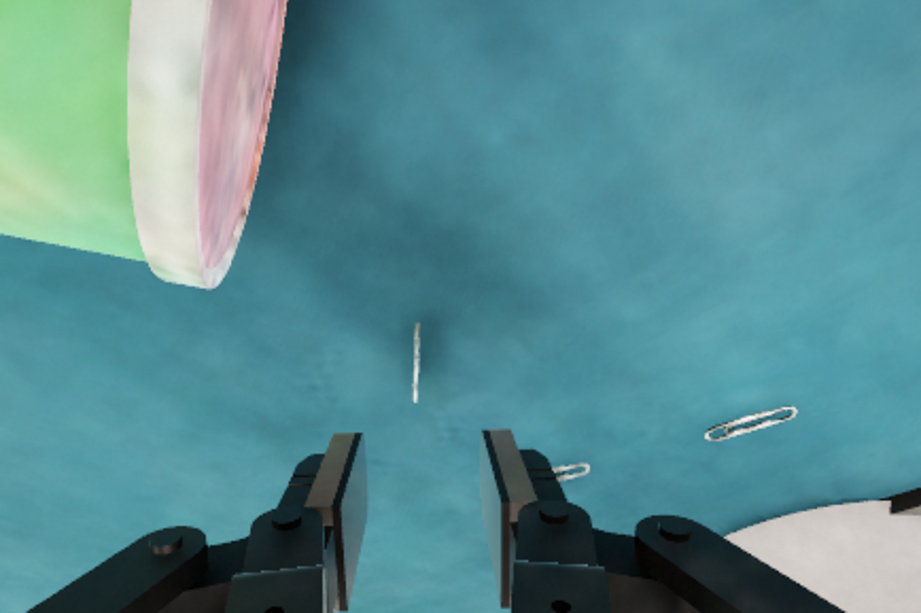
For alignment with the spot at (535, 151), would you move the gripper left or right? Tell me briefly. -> Right.
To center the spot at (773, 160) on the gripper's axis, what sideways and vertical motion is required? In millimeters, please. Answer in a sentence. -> Shift 78 mm to the right and 71 mm up.
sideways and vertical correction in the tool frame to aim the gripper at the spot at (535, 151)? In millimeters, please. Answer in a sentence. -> Aligning the claw with the spot at (535, 151) in the gripper frame takes 25 mm to the right and 73 mm up.
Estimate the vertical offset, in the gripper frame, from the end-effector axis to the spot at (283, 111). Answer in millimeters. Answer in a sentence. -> The gripper's vertical error to the spot at (283, 111), expressed in its own frame, is 81 mm up.
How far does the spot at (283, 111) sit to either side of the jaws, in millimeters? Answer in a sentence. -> It's 29 mm to the left.
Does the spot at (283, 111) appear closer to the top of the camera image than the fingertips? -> Yes.
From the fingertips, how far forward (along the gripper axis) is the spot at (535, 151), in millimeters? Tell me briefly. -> About 14 mm.
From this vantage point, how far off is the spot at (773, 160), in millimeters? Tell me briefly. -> Roughly 147 mm from the viewpoint.
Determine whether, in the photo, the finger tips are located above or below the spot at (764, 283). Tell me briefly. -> In the photo, the finger tips are below the spot at (764, 283).
